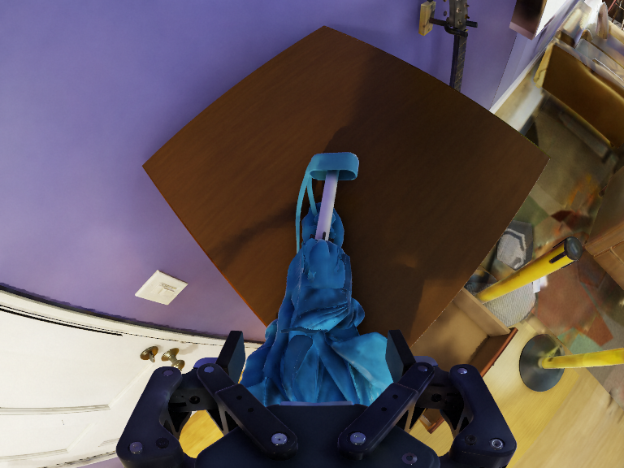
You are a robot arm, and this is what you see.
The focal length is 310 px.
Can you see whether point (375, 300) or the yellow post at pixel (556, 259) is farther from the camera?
the yellow post at pixel (556, 259)
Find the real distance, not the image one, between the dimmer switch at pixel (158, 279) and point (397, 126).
about 22 inches
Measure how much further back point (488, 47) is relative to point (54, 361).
about 24 inches
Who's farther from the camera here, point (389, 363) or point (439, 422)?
point (439, 422)
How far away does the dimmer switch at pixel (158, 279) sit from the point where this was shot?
about 24 inches
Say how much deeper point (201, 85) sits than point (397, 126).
about 2 inches
